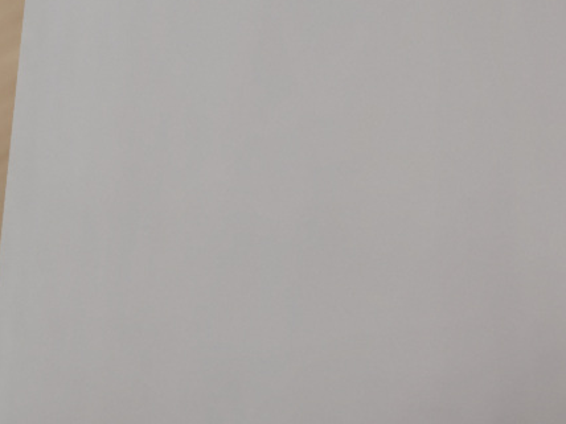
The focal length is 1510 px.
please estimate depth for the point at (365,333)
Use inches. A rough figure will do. 3
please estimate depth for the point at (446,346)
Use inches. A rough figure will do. 3
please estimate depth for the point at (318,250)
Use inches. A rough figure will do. 3
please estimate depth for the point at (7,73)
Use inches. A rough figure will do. 7
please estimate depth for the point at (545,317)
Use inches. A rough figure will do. 3
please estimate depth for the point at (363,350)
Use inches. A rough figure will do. 3
